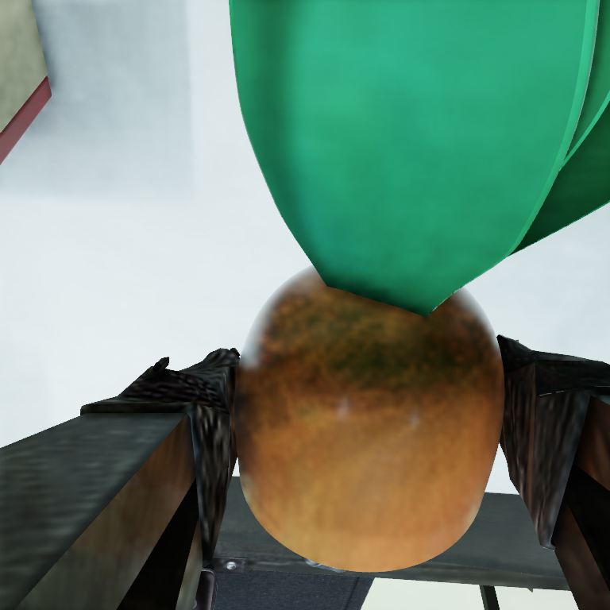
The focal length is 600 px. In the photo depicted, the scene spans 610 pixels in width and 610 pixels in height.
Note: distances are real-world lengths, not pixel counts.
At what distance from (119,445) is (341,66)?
41 millimetres

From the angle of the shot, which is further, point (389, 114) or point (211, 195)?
point (211, 195)

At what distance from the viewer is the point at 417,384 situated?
6.8 centimetres

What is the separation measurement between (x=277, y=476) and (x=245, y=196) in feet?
0.456

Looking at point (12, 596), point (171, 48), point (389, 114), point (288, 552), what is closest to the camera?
point (12, 596)

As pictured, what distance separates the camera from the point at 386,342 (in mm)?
69

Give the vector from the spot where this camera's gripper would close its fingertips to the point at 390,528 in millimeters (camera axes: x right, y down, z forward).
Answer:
(1, 19, -21)

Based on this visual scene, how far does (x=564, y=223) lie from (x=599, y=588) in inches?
1.64

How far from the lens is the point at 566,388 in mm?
74

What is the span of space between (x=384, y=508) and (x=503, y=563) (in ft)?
1.211

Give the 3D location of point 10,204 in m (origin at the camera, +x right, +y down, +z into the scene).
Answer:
(-0.100, -0.034, 0.204)

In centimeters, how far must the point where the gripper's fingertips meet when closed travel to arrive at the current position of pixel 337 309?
2.8

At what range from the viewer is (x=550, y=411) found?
2.84 inches

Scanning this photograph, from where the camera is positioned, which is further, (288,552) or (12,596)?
(288,552)

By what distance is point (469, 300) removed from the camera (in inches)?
3.06

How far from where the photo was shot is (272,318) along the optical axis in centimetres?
7.7

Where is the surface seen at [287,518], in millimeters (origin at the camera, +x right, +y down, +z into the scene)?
(-2, 29, 81)

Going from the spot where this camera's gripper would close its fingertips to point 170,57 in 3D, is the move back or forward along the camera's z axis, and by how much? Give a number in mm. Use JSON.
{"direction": "forward", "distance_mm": 74}

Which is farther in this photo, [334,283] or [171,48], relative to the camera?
[171,48]

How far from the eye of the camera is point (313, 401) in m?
0.070

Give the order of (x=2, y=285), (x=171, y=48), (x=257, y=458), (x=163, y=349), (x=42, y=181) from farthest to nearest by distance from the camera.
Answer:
1. (x=163, y=349)
2. (x=2, y=285)
3. (x=42, y=181)
4. (x=171, y=48)
5. (x=257, y=458)

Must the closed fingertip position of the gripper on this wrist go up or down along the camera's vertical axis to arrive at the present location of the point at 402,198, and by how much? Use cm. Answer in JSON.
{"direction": "up", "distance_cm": 2.1}

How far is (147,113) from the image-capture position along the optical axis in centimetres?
18.3

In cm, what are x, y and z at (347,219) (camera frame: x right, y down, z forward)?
(0.5, -0.9, 6.6)

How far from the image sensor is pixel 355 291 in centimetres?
7.3

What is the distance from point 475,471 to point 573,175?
38mm

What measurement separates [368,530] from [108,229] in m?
0.165
